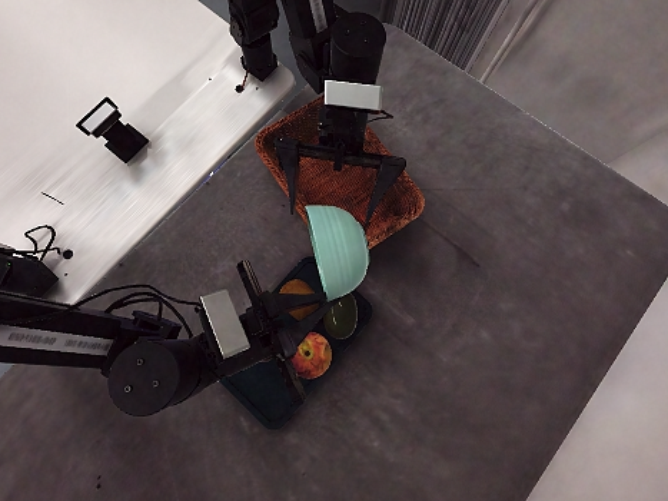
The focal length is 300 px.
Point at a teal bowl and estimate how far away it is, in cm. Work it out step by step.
Location: (342, 259)
Edges: (330, 206), (351, 291)
Size in the image = sqrt((351 - 330)^2 + (291 - 206)^2) = 88 px
Actual size: about 9.9 cm
Depth = focal length * actual size / size in the image = 300 * 9.9 / 88 = 33.8 cm
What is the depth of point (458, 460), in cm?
48.8
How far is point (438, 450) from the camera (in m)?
0.49
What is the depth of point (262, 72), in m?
0.64
